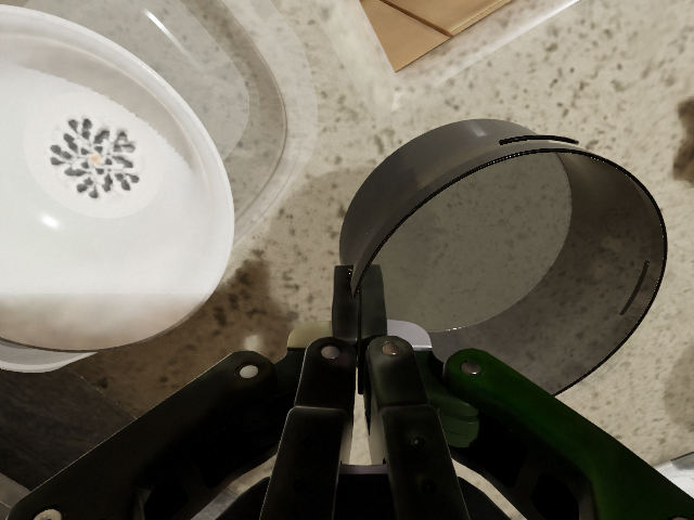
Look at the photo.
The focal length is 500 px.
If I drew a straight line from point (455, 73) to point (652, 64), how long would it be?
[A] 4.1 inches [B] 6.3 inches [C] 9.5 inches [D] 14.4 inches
[A]
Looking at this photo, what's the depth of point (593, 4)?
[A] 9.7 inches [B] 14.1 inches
[A]
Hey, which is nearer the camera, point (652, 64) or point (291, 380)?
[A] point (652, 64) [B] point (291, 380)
[B]
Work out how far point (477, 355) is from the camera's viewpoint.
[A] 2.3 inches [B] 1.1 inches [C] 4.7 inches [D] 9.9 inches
[C]
